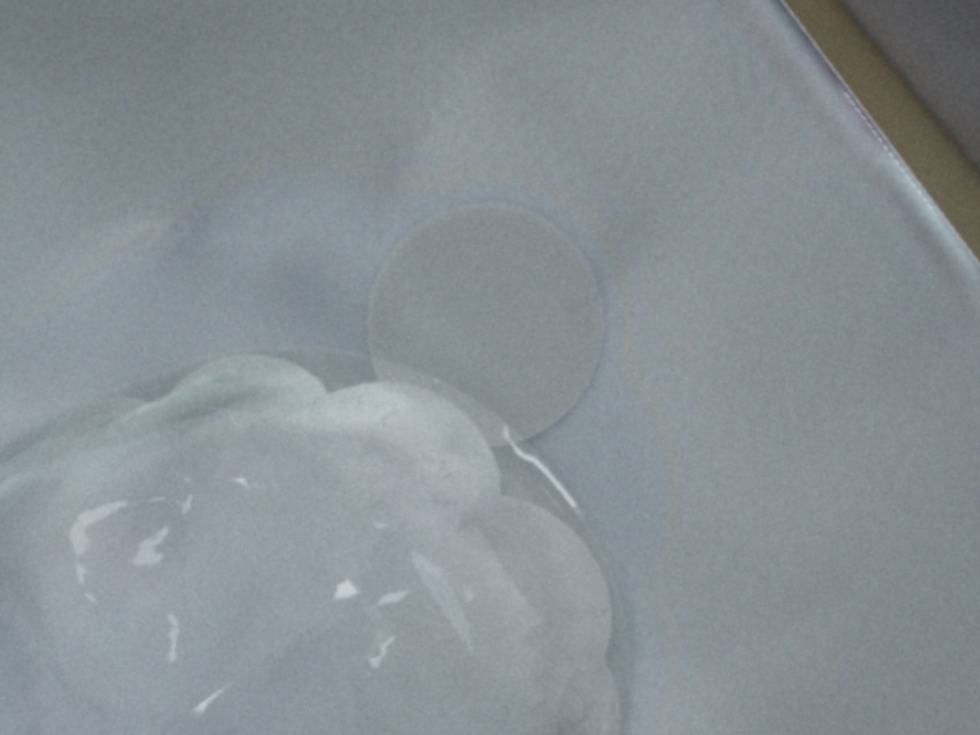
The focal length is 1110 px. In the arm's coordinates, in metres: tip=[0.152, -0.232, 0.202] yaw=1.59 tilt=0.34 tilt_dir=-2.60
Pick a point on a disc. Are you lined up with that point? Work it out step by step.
Disc: pixel (500, 264)
Spot straight below the gripper: (694, 527)
Error right in the image: about -0.042 m
Error up in the image: about 0.056 m
Image right, in the arm's axes = (cos(yaw), sin(yaw)) = (cos(1.59), sin(1.59)) = (-0.019, 1.000)
Image up, in the arm's axes = (-sin(yaw), cos(yaw)) = (-1.000, -0.019)
Move = error right * image right + error up * image up = -0.042 * (-0.019, 1.000) + 0.056 * (-1.000, -0.019) = (-0.055, -0.043) m
Target = tip + move = (0.152, -0.232) + (-0.055, -0.043) = (0.097, -0.275) m
Length of the move = sqrt((-0.055)^2 + (-0.043)^2) = 0.070 m
Lined up (within 0.02 m)? 0.070 >= 0.02, so no
